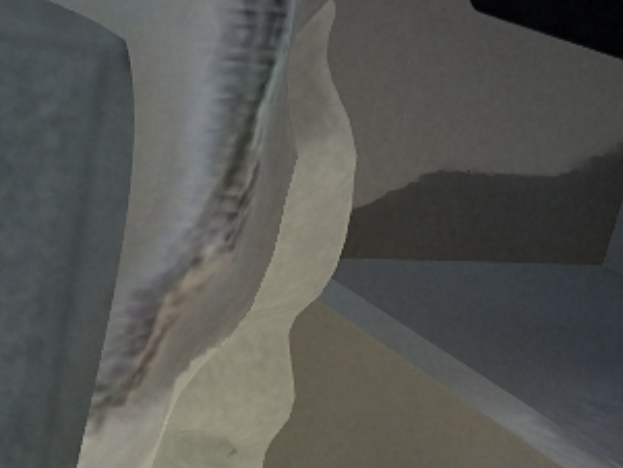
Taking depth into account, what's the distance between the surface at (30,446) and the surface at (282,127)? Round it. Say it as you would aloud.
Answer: seven centimetres
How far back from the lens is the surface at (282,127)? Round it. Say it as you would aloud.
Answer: nineteen centimetres
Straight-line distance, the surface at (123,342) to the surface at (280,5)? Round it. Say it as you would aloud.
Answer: six centimetres
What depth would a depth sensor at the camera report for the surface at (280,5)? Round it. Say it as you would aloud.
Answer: eighteen centimetres
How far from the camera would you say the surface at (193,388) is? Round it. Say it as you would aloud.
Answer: twenty-seven centimetres
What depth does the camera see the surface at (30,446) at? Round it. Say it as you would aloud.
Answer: sixteen centimetres
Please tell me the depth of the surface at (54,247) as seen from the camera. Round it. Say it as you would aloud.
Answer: sixteen centimetres
